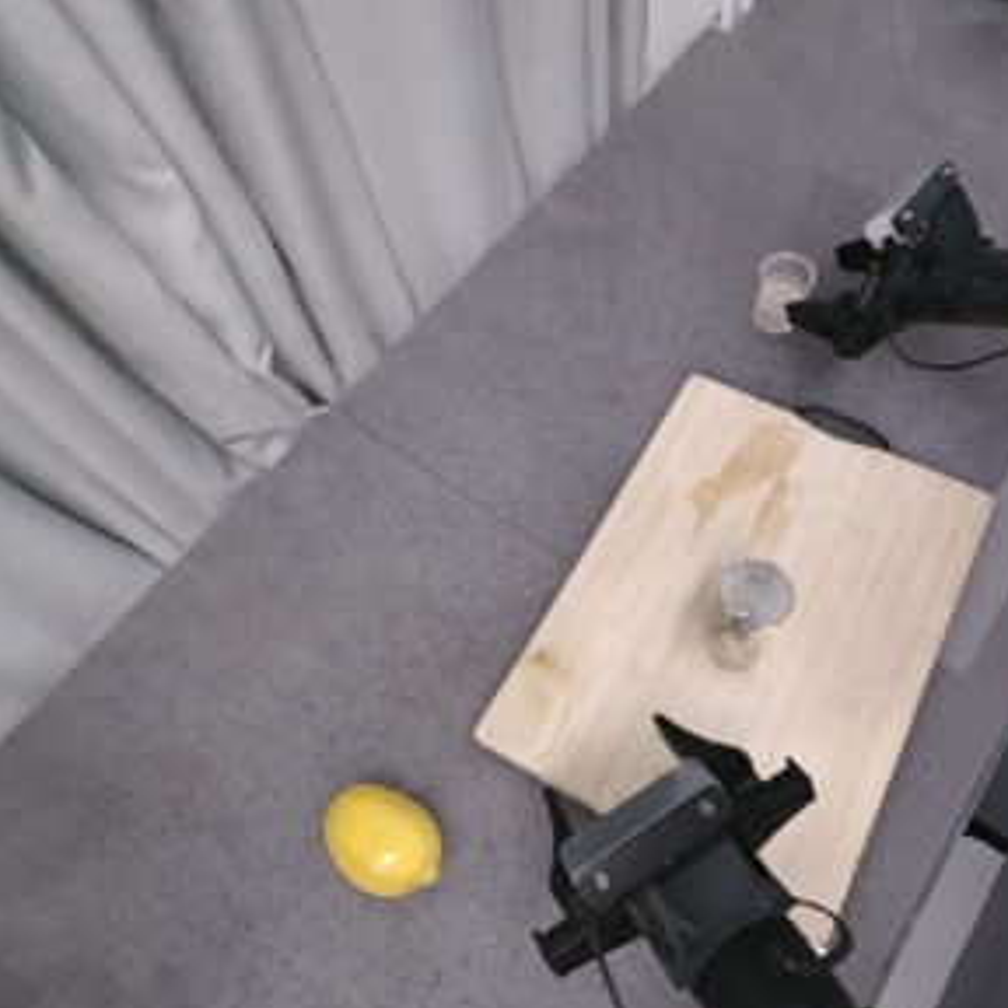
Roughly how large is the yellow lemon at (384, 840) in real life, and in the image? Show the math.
Physical size ≈ 7.6 cm
Edge pixels: (326, 840), (440, 840)
Size in the image = 440 - 326 = 114 px
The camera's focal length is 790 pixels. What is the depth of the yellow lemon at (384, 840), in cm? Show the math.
Distance = focal length · physical size / size in the image = 790 · 7.6 / 114 = 52.7 cm
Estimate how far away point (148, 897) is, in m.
0.572
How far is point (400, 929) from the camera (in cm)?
55.3
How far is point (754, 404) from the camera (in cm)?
70.1
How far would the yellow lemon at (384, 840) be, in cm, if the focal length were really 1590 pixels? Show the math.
Distance = focal length · physical size / size in the image = 1590 · 7.6 / 114 = 106.0 cm
